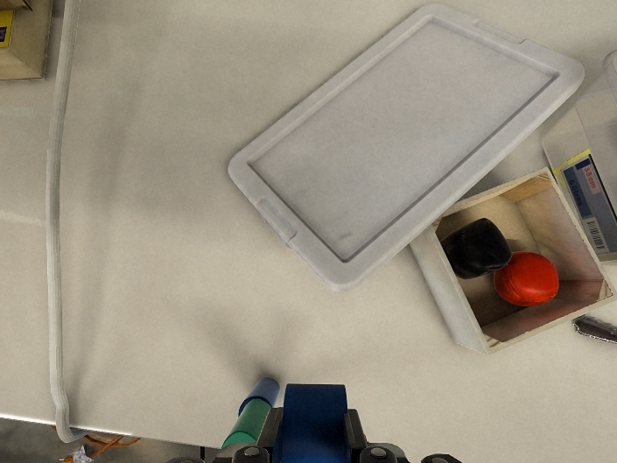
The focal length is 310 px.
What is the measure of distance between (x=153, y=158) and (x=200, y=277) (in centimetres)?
15.3

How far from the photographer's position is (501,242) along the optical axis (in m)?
0.29

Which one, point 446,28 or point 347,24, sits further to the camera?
point 347,24

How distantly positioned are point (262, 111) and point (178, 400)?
0.33 metres

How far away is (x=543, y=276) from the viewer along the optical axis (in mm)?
289

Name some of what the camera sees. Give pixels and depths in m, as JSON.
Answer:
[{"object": "white tote lid", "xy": [345, 166], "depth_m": 0.324}, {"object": "white power cable", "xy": [63, 74], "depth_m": 0.283}, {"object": "short blue toy cylinder", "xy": [319, 453], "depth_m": 0.131}]

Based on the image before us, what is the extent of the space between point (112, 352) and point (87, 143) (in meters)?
0.24

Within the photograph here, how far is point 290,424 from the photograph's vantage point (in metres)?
0.13

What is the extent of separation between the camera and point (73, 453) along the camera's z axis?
108.1 centimetres

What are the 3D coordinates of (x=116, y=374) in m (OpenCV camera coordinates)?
(-0.201, 0.150, 0.329)

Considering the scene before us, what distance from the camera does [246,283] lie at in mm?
344

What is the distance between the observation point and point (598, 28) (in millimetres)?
394

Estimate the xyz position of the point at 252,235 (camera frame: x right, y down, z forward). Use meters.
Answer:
(-0.063, 0.004, 0.354)

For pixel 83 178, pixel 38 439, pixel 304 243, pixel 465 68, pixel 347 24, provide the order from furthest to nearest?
pixel 38 439, pixel 347 24, pixel 83 178, pixel 465 68, pixel 304 243

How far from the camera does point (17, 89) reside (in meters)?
0.39

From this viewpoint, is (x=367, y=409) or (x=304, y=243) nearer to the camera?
(x=304, y=243)

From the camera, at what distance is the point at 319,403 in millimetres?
140

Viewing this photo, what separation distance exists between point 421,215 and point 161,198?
28.4cm
